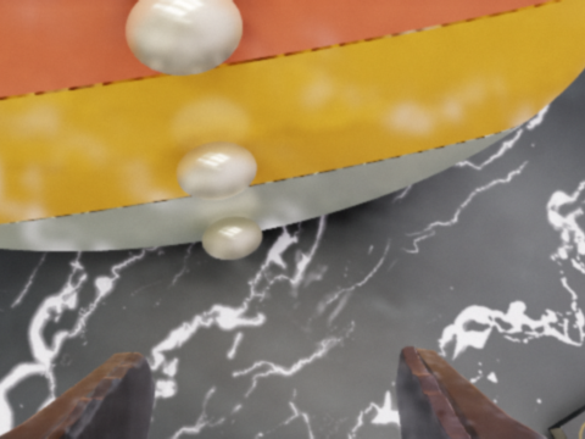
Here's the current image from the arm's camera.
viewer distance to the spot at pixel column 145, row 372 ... 0.143 m
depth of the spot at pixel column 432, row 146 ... 0.281 m
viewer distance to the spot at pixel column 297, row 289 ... 0.368 m
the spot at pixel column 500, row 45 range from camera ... 0.216 m
